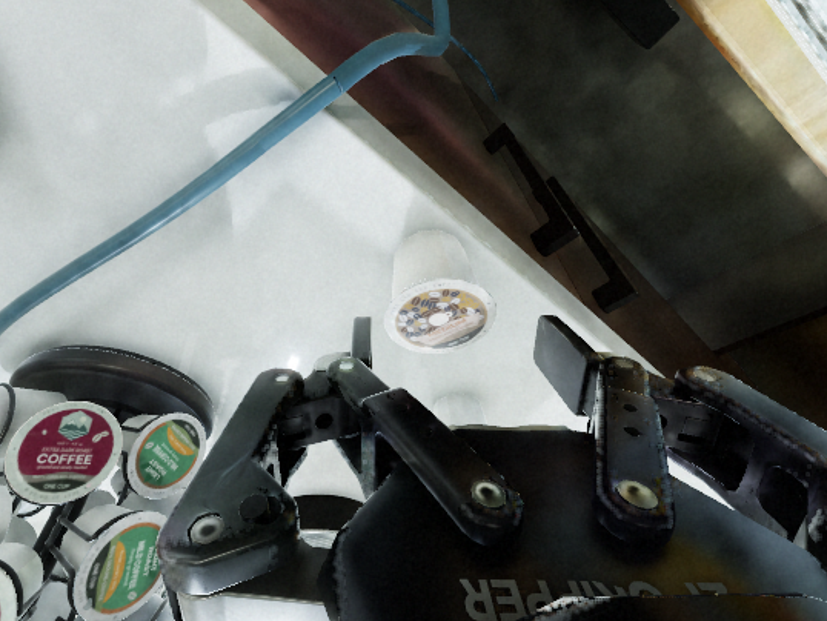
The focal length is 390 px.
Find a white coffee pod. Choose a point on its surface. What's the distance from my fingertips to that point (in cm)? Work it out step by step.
Where the fingertips would meet: at (450, 329), depth ≈ 17.0 cm
White coffee pod: at (432, 297), depth ≈ 16.8 cm
Forward = object depth − fingertip depth = 16.8 − 17.0 = -0.2 cm
Right of the fingertips ≈ -0.7 cm
Down from the fingertips ≈ -1.4 cm
Total distance = √(forward² + right² + down²) = √((-0.2)² + (-0.7)² + (-1.4)²) = 1.6 cm
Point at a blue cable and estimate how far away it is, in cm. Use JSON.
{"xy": [103, 249], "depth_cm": 17.3}
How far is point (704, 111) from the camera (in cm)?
99.1
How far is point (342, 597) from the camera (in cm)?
6.1
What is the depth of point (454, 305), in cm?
17.1
